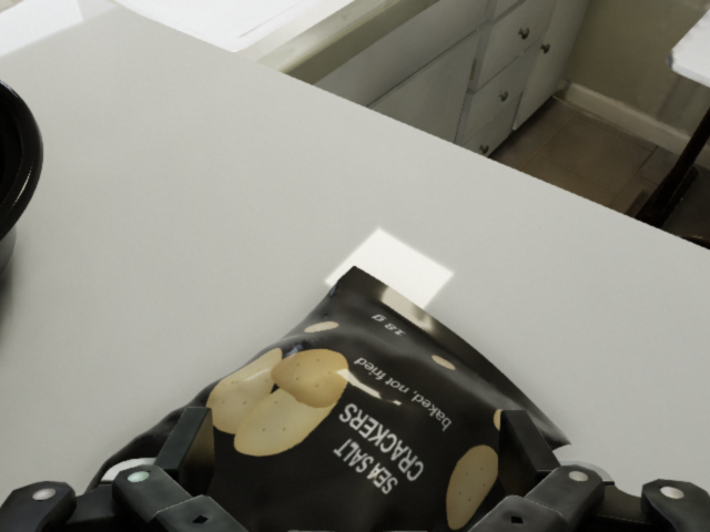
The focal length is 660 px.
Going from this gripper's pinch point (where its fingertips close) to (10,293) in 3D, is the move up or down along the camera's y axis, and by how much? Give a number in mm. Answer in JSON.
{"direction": "up", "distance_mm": 36}

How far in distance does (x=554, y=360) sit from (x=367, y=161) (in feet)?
0.511

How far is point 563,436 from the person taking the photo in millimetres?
260

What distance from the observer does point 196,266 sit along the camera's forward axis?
327mm

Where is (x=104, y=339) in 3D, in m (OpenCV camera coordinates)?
(-0.112, 0.033, 0.297)

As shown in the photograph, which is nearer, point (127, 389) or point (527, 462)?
point (527, 462)

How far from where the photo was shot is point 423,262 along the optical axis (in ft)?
1.111

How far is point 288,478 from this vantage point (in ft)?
0.707

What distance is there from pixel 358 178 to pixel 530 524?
0.270 metres

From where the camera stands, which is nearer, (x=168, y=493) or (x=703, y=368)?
(x=168, y=493)

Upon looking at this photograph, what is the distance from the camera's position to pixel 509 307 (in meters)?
0.324

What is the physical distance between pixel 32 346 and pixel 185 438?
15.5cm

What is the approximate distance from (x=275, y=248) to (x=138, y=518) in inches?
8.26

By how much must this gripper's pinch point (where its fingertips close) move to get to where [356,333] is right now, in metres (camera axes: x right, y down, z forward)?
(0.000, -0.022, 0.055)

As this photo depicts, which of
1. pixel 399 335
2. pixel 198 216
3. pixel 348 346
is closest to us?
pixel 348 346

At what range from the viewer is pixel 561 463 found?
16.6cm

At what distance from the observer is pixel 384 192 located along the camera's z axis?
369 millimetres

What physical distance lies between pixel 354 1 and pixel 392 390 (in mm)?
985

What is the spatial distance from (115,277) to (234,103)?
0.145 meters

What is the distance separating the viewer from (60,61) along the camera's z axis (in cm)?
42.6

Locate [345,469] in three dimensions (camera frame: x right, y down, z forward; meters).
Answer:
(-0.003, 0.066, 0.215)

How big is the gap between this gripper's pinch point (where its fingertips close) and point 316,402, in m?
0.026

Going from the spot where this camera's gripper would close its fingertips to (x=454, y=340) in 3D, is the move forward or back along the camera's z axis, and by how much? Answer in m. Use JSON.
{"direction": "forward", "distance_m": 0.081}

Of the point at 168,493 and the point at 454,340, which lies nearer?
the point at 168,493

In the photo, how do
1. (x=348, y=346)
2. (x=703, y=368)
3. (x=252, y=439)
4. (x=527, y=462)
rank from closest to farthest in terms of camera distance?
(x=527, y=462) → (x=252, y=439) → (x=348, y=346) → (x=703, y=368)

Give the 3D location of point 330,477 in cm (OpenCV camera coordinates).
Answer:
(-0.8, 6.8, 21.4)

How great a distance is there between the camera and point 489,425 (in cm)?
23.8
